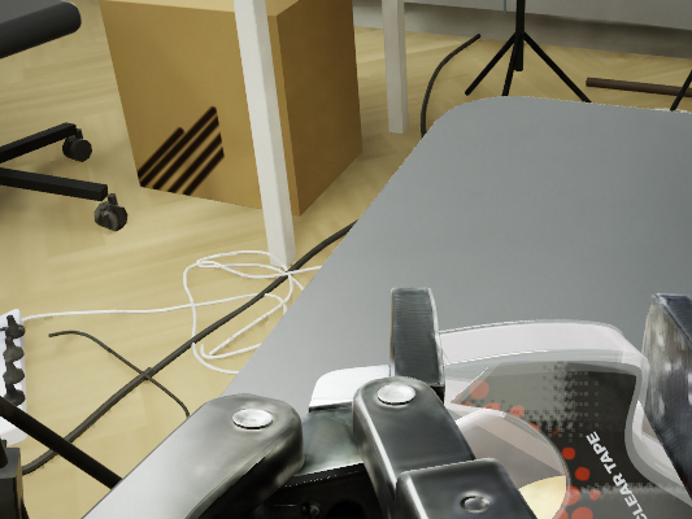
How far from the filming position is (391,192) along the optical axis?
555 millimetres

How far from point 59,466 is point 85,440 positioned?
0.061m

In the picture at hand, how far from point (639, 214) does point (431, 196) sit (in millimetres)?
119

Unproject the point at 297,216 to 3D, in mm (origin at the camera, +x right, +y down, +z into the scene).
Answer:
(-105, -95, 2032)

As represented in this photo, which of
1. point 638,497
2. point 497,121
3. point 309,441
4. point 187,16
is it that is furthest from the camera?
point 187,16

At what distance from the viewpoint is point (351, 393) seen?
132 millimetres

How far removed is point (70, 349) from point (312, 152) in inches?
26.41

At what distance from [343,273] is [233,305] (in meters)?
1.301

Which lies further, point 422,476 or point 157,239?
point 157,239

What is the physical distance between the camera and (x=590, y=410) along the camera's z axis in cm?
16.4

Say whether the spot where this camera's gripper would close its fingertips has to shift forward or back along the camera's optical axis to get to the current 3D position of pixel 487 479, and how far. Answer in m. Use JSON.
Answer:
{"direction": "back", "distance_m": 0.072}

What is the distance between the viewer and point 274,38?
5.949 feet

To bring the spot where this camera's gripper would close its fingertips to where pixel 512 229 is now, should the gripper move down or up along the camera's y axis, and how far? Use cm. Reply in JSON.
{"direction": "up", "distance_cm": 3.1}

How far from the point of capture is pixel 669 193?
0.530 m

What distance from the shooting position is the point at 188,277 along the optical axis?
1.861 meters

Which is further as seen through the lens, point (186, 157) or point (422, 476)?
point (186, 157)

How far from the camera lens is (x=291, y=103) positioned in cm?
190.0

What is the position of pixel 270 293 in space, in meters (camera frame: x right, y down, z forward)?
(-0.145, 0.066, 1.790)

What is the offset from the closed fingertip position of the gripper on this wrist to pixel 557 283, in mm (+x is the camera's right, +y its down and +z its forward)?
(73, -2, 296)

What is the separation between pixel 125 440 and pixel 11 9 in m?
0.918

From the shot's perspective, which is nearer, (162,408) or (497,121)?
(497,121)

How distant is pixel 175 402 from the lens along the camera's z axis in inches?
60.87

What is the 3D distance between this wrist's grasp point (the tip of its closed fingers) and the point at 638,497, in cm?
3.6

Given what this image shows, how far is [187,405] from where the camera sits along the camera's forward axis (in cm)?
153.8

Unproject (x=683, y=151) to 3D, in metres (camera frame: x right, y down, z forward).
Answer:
(0.210, -0.067, 0.572)

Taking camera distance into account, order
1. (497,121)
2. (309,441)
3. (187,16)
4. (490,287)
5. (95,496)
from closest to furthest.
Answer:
(309,441) → (490,287) → (497,121) → (95,496) → (187,16)

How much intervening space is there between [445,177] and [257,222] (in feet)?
4.848
